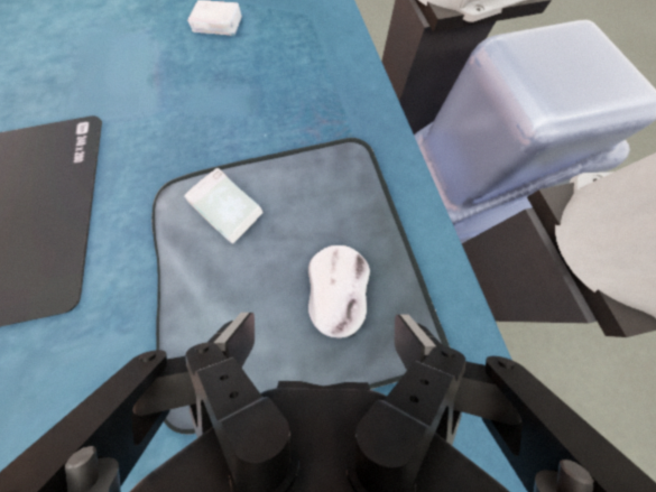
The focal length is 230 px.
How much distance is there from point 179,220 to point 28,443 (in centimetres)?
25.6

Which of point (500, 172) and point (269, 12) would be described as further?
point (269, 12)

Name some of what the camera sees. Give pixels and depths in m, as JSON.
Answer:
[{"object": "white computer mouse", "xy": [329, 279], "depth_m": 0.229}, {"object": "green tissue pack", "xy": [211, 204], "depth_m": 0.264}]

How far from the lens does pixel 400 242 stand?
0.899 ft

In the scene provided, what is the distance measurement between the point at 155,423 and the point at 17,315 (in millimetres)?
330

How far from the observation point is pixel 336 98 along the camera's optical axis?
0.350 meters

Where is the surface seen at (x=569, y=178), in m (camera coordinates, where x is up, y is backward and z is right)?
(0.114, -0.404, 0.405)

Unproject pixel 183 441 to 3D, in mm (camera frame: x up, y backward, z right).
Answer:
(-188, -217, -141)

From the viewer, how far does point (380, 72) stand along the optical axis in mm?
367

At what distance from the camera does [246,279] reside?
0.846ft

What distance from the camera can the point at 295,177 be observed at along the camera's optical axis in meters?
0.299

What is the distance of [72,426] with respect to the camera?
0.058 meters

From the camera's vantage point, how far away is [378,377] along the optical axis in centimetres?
23.1

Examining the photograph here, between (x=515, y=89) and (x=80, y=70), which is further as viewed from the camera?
(x=80, y=70)

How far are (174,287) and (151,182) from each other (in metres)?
0.157

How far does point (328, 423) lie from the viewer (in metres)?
0.063

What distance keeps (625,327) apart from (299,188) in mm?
370

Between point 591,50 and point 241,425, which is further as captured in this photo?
point 591,50
